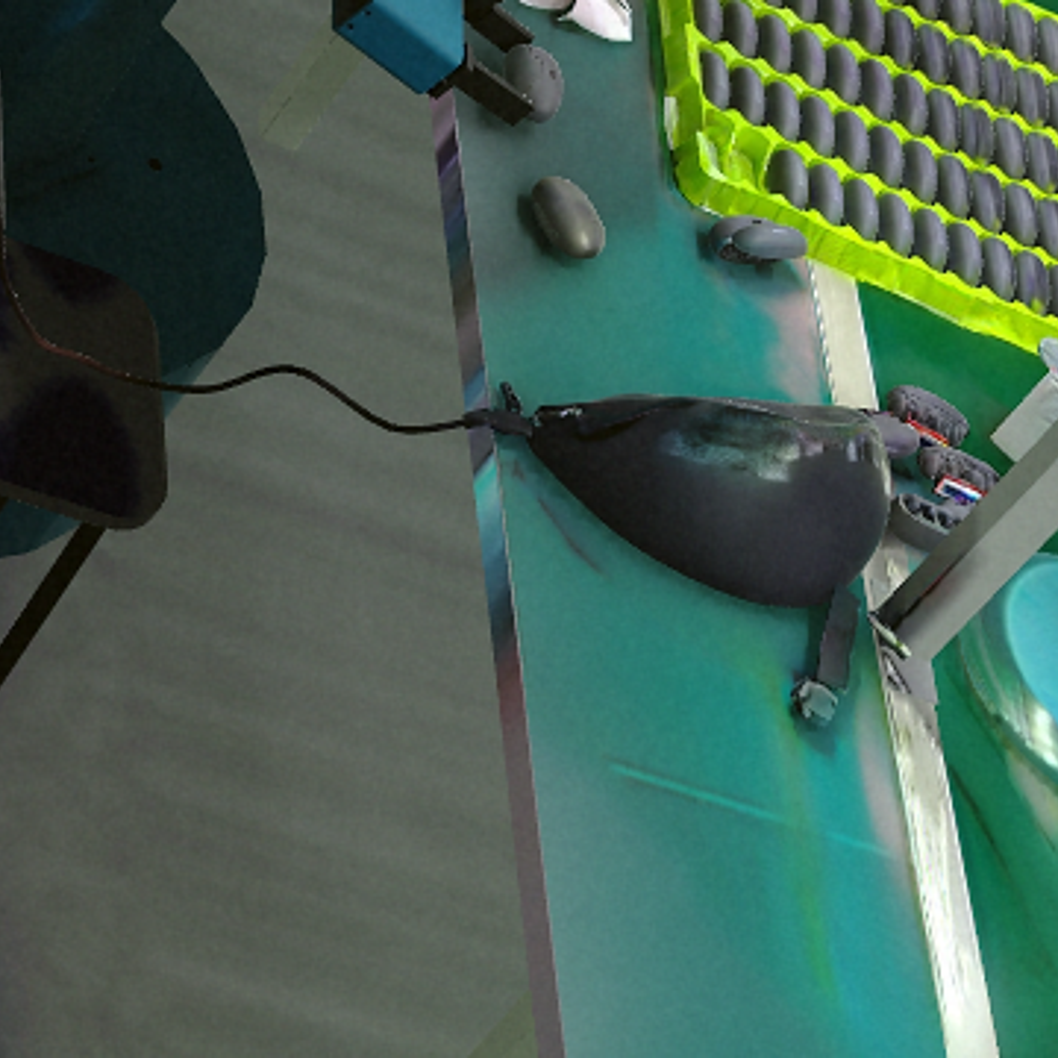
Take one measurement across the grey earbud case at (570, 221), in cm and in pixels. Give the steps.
True span ≈ 6.7 cm
Edge pixels: (542, 179), (593, 255)
Span in pixels = √((593 - 542)² + (255 - 179)²) = 92 px
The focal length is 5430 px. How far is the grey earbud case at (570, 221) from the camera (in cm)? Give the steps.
Depth = focal length · true span / span in pixels = 5430 · 6.7 / 92 = 395.4 cm
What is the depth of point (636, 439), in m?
3.637
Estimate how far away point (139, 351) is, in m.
4.014
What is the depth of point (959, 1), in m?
4.268
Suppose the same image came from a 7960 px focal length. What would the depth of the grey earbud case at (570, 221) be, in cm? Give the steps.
Depth = focal length · true span / span in pixels = 7960 · 6.7 / 92 = 579.7 cm
